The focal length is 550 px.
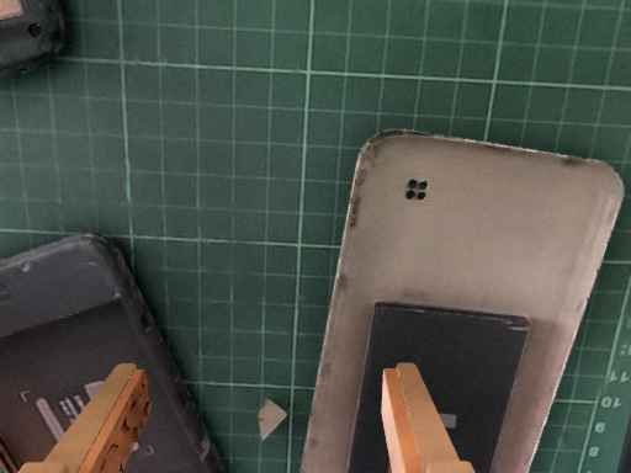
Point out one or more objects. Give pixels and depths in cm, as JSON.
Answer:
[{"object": "paper scrap", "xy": [274, 416], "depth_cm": 18.1}, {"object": "phone back cover", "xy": [465, 237], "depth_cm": 16.2}]

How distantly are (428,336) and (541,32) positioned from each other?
3.57 inches

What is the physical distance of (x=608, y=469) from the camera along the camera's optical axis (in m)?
0.191

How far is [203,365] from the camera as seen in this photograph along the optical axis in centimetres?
17.9

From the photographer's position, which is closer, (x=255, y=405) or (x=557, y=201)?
(x=557, y=201)

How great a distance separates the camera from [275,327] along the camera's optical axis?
0.571ft

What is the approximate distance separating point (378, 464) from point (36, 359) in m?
0.115

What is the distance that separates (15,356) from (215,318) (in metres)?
0.064

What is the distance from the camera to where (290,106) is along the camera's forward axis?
15.2 centimetres

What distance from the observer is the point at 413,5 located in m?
0.144

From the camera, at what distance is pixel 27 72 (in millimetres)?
150

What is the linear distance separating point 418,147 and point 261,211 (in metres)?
0.048

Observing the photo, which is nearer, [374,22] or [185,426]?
[374,22]

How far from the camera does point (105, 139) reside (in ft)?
0.510

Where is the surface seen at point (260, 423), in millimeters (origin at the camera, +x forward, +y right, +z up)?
(182, -18, -62)

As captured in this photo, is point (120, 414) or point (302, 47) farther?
point (302, 47)

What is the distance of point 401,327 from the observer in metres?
0.166

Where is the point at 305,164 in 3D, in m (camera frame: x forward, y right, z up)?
(0.158, -0.003, 0.021)
